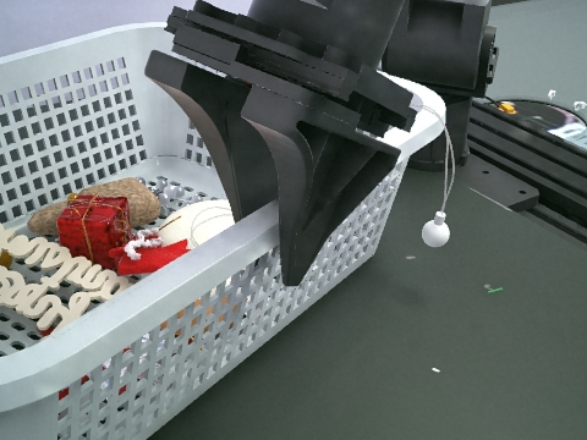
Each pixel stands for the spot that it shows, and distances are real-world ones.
Straight-line distance, the spot at pixel column 514, row 313 to the spot at pixel column 472, row 122: 30 centimeters.
The distance from the camera to the spot at pixel column 286, row 226 is 33 centimeters.
The spot at pixel column 514, row 313 appears at a camera distance of 47 centimeters.
Out of the spot at pixel column 394, row 363 and the spot at pixel column 154, row 115, closest to the camera is the spot at pixel column 394, row 363.
The spot at pixel column 144, row 88 has a depth from the camera of 60 centimeters.
